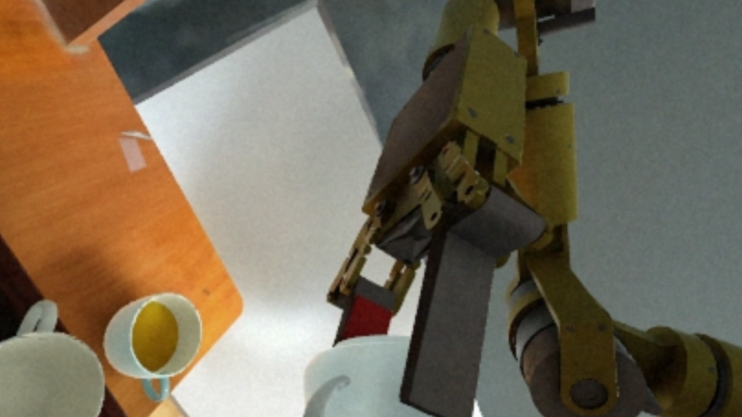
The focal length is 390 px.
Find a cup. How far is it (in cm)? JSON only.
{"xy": [166, 333], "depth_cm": 32.4}
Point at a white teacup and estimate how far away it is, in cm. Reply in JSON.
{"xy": [351, 412], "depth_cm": 12.0}
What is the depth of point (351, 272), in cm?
20.5
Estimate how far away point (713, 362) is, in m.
0.298
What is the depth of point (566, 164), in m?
0.335
